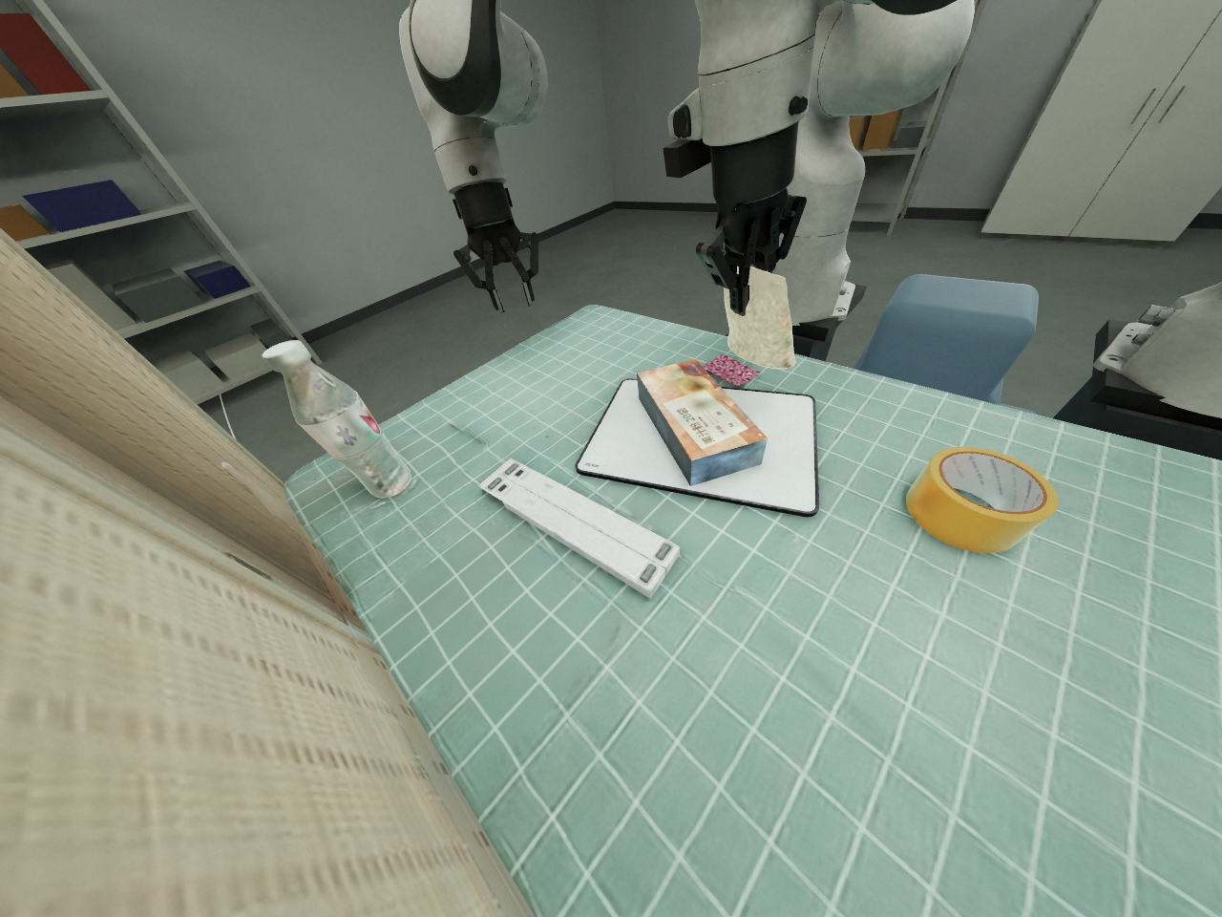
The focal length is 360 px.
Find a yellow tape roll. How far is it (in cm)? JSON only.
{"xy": [960, 527], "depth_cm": 34.7}
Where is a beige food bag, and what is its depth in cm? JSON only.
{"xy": [764, 332], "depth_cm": 44.1}
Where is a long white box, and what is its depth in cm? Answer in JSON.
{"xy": [579, 530], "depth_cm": 41.2}
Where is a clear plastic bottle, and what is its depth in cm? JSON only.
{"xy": [326, 408], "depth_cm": 39.9}
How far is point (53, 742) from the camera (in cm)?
11.7
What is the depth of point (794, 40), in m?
0.264
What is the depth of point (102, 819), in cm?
11.3
